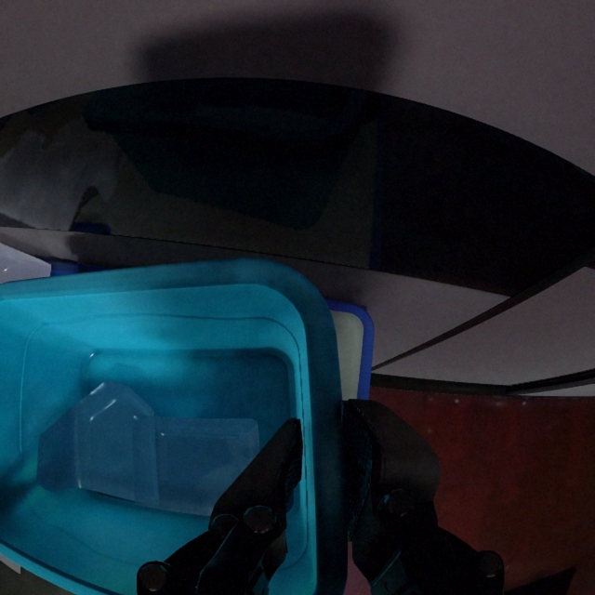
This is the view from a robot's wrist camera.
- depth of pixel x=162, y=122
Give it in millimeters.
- 86 mm
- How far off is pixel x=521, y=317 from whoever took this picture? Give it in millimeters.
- 301 mm
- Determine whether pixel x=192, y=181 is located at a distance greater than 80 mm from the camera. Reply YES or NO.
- YES
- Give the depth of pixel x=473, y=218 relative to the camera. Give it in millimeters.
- 108 mm
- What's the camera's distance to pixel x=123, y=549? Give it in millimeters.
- 100 mm
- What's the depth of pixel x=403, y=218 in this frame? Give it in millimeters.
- 119 mm
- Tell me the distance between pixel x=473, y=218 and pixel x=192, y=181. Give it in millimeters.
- 116 mm
